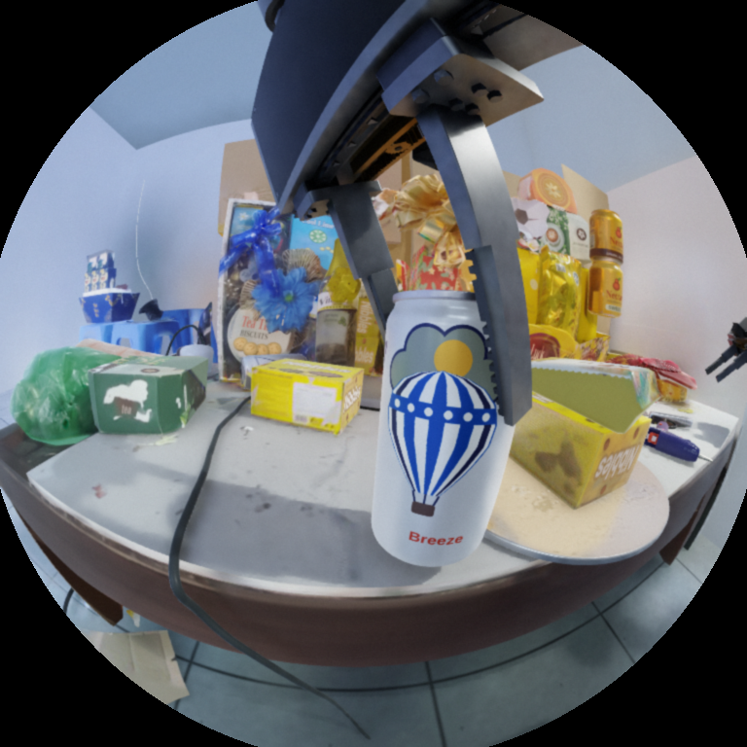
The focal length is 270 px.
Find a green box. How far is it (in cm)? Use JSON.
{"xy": [129, 385], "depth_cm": 18.7}
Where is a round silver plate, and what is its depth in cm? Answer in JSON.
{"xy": [521, 515], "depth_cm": 13.7}
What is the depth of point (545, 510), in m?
0.138
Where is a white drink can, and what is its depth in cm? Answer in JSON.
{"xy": [423, 414], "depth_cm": 8.5}
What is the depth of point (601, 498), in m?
0.137
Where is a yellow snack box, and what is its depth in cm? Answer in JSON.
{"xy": [300, 400], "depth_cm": 27.7}
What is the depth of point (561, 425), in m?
0.157
